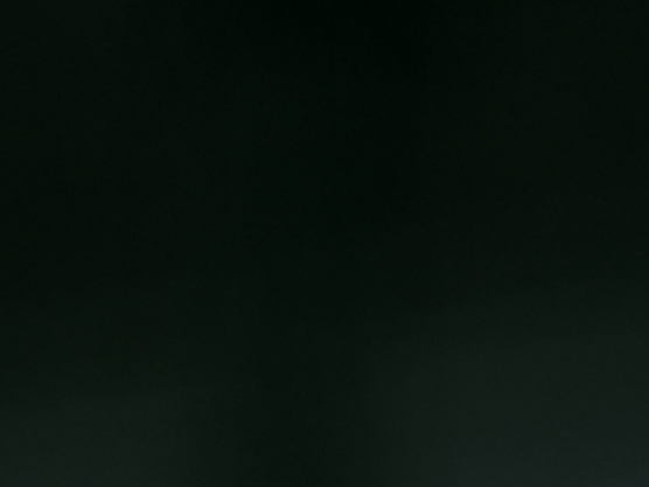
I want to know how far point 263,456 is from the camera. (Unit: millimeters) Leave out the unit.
117

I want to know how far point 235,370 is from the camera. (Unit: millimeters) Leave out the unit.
111

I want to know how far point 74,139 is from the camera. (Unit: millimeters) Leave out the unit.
97

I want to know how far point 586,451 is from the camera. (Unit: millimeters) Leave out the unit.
116

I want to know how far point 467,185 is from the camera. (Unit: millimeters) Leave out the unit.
99

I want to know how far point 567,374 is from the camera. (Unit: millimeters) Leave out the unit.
111

